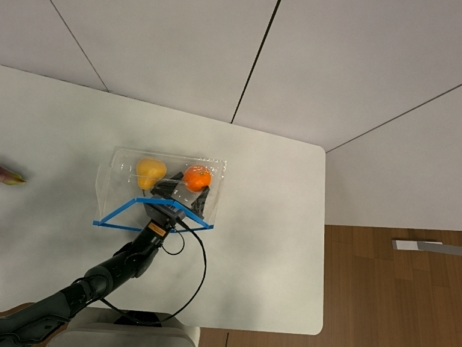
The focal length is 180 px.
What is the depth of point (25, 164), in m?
0.464
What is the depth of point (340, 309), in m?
1.273
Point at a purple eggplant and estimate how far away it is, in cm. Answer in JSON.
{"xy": [9, 176], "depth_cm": 42.1}
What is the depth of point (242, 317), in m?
0.481
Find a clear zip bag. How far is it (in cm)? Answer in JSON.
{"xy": [178, 175], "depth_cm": 40.4}
